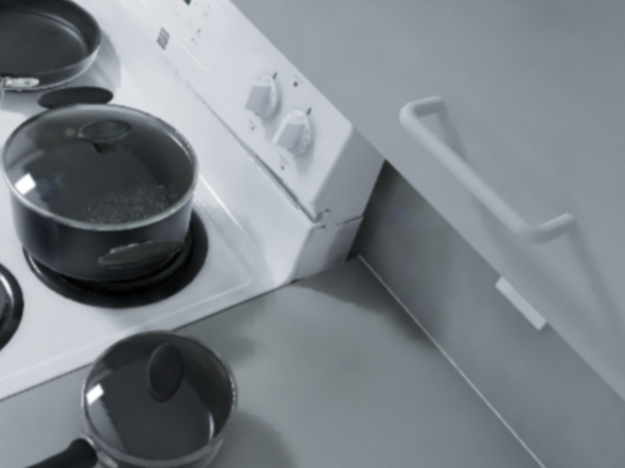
(1) Which is further into the scene, the glass lid at 165,412 or the pot at 78,246?
Solution: The pot.
(2) the stove knob at 254,99, width
Solution: 4.1 cm.
(3) distance camera the stove knob at 254,99
Solution: 83.2 cm.
